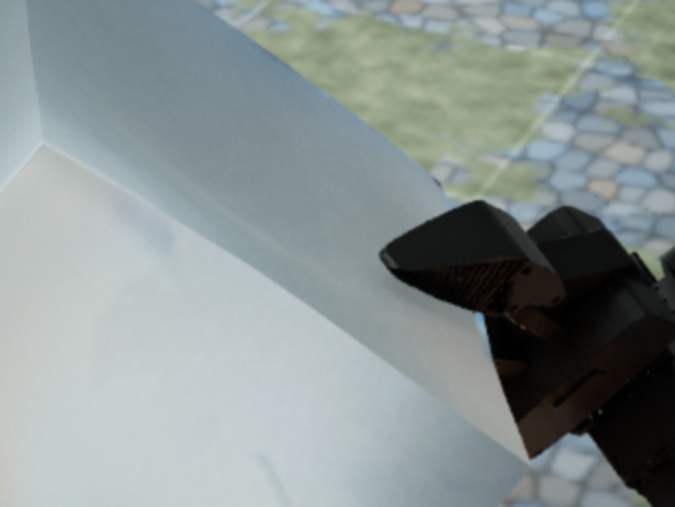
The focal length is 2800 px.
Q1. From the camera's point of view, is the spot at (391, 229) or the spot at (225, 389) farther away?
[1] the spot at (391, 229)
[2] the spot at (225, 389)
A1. 1

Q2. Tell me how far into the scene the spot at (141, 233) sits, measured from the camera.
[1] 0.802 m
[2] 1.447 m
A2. 1

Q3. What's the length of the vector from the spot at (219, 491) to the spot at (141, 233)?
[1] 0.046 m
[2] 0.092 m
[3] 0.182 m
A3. 2

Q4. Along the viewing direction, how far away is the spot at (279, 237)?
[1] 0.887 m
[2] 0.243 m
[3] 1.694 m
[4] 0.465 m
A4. 1

